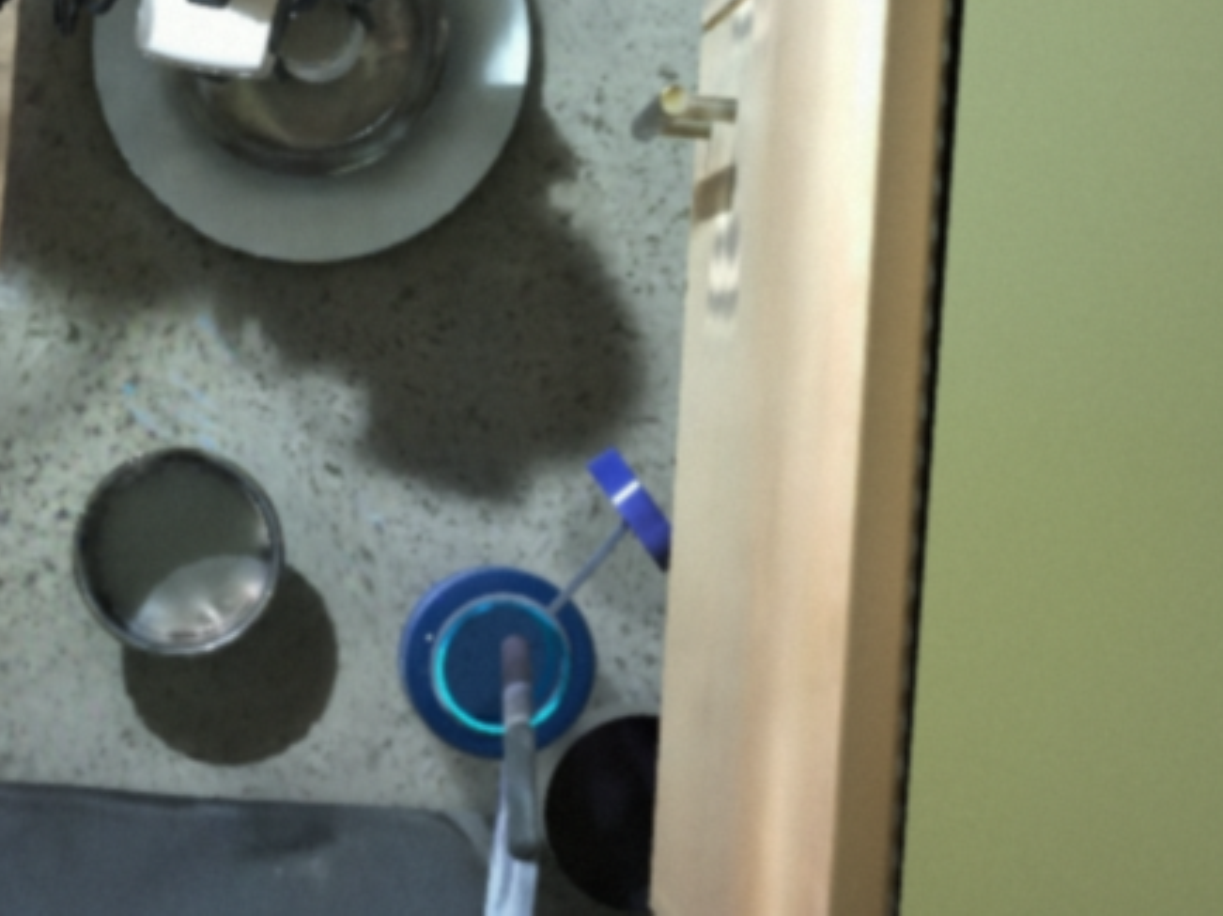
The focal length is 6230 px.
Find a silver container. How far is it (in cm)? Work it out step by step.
Position in the image: (181, 596)
Edges: (73, 553), (284, 553)
Size in the image = 284 - 73 = 211 px
Actual size ≈ 10.5 cm
Depth = focal length · actual size / size in the image = 6230 · 10.5 / 211 = 310.0 cm
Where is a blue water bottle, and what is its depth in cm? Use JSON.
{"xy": [472, 624], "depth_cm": 318.7}
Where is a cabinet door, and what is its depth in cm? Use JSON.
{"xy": [784, 725], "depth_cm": 201.9}
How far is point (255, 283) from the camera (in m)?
3.188
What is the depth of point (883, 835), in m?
1.835
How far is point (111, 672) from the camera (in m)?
3.179
